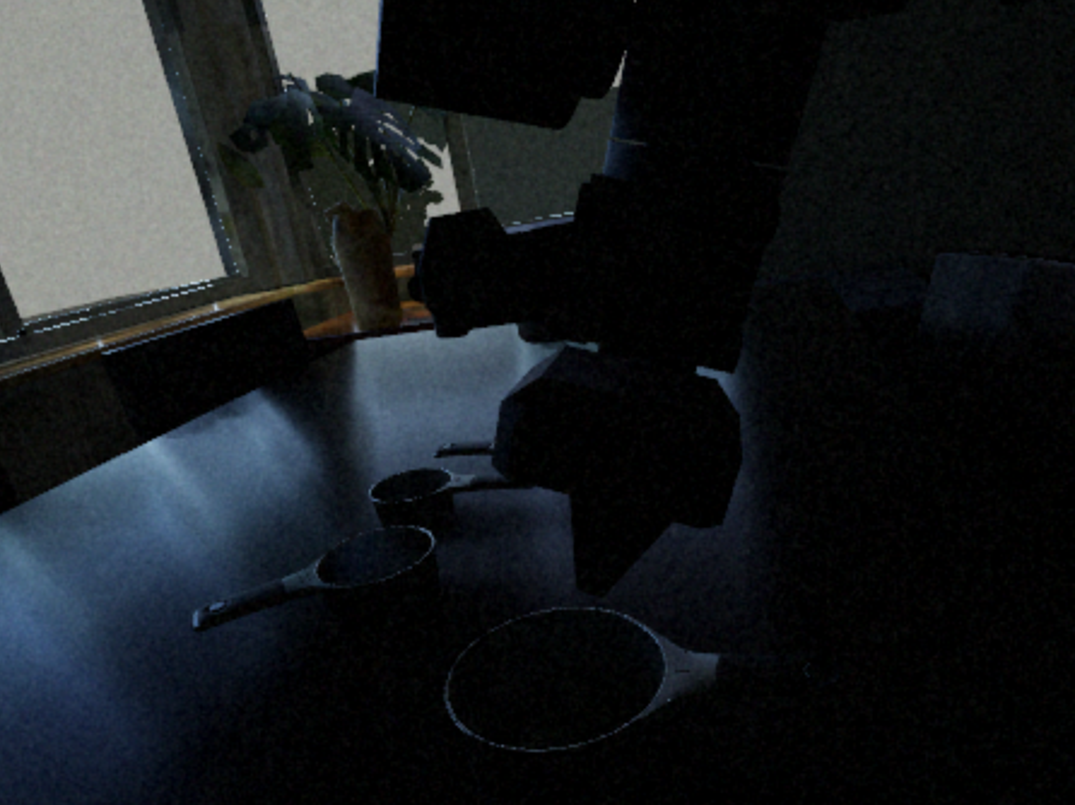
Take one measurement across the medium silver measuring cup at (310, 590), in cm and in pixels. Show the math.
Actual size ≈ 13.6 cm
Opposite edges: (195, 610), (438, 570)
Size in pixels = sqrt((438 - 195)^2 + (610 - 570)^2) = 246 px
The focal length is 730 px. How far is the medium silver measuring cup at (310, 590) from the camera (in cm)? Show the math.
Distance from the camera = focal length * actual size / size in pixels = 730 * 13.6 / 246 = 40.4 cm
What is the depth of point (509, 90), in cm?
19.7
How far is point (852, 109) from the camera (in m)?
1.627
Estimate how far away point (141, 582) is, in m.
0.546
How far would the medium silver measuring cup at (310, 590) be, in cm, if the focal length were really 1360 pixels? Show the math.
Distance from the camera = focal length * actual size / size in pixels = 1360 * 13.6 / 246 = 75.2 cm
